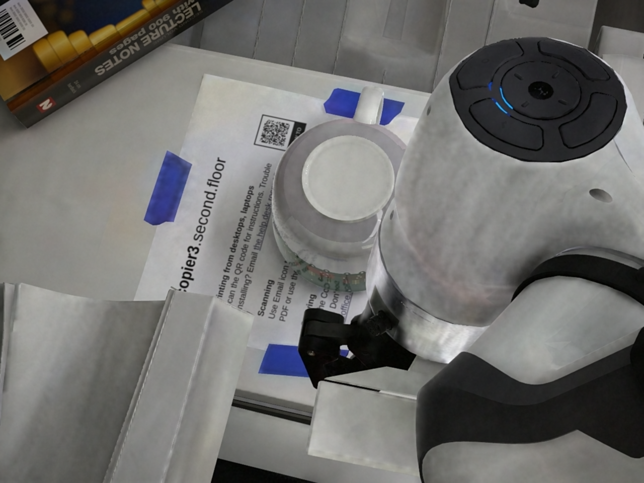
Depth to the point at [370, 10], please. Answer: 108.4 cm
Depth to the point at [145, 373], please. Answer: 56.9 cm
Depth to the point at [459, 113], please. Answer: 47.5 cm
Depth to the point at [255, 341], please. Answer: 91.9 cm
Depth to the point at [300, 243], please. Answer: 86.8 cm
